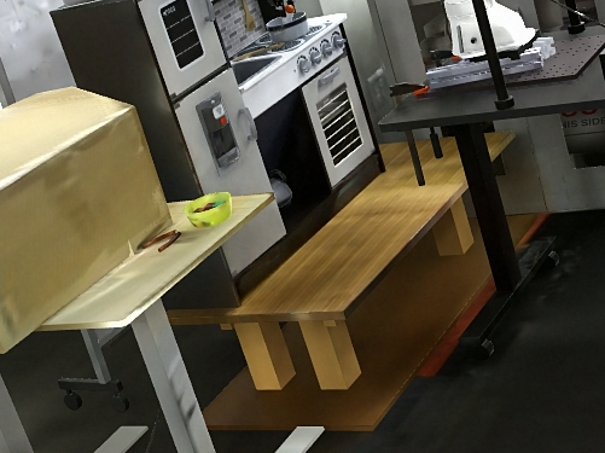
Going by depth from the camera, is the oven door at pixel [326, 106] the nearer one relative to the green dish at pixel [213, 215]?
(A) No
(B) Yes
(A)
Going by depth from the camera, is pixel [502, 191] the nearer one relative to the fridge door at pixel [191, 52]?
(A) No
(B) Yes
(A)
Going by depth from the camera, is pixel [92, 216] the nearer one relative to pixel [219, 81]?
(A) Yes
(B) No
(A)
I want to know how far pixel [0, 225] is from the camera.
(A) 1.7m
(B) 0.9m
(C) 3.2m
(C)
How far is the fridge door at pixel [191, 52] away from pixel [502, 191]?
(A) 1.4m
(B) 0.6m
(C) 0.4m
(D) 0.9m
(A)
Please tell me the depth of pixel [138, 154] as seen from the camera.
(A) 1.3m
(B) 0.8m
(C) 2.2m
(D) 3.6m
(D)
